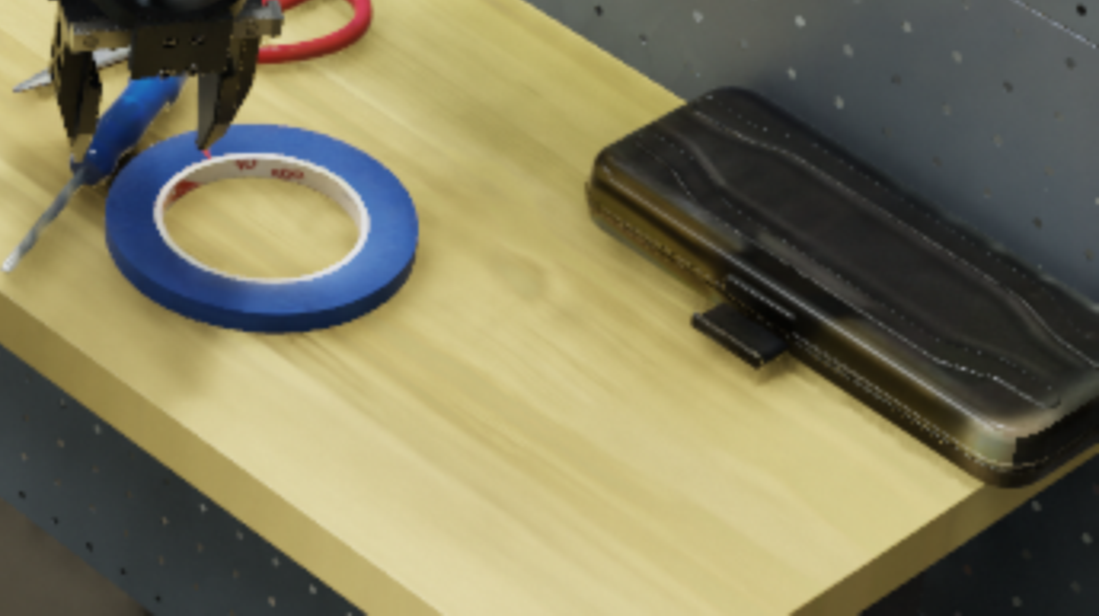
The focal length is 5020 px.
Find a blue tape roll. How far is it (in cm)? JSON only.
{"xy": [174, 279], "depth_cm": 190.0}
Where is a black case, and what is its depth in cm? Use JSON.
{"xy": [956, 355], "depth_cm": 186.4}
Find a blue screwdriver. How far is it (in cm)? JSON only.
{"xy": [107, 142], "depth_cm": 195.9}
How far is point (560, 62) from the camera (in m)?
2.053
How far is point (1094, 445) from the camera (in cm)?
186.8
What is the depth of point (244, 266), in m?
1.927
